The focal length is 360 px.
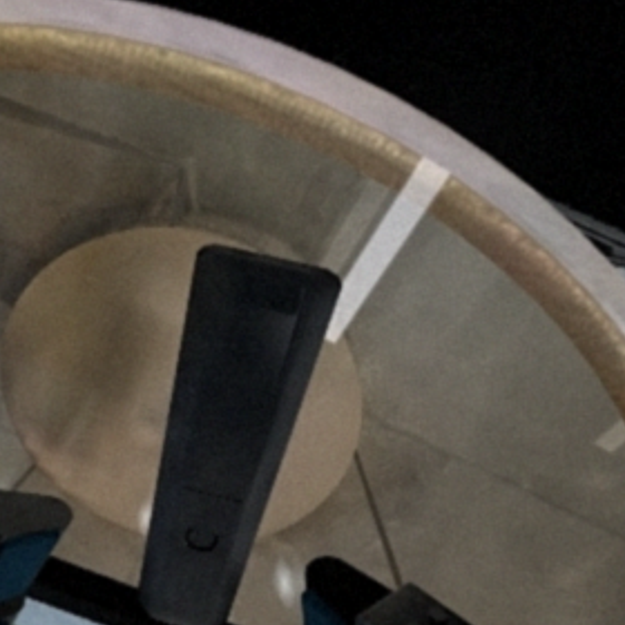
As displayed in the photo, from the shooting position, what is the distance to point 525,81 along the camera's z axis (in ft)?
0.68

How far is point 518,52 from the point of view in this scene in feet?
0.66

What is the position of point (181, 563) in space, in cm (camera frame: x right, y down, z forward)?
(-6.0, 10.4, 12.7)

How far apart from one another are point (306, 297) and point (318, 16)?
152 mm

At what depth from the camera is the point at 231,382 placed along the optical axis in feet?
0.33

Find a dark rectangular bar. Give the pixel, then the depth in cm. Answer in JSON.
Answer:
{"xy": [217, 521], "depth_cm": 12.2}

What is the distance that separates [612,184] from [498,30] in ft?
0.30

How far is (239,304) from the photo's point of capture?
0.09m

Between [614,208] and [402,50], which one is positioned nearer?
[402,50]

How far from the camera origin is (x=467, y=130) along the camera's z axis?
0.683 ft

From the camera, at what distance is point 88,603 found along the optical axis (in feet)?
0.44

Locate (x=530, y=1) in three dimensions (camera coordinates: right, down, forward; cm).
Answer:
(7.6, -12.8, 19.7)

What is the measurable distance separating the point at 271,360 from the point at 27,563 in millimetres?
93

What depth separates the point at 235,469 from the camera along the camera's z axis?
0.362 ft

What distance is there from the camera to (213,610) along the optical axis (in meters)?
0.14

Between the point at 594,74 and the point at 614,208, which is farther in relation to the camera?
the point at 614,208

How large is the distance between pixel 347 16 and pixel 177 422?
0.19 m
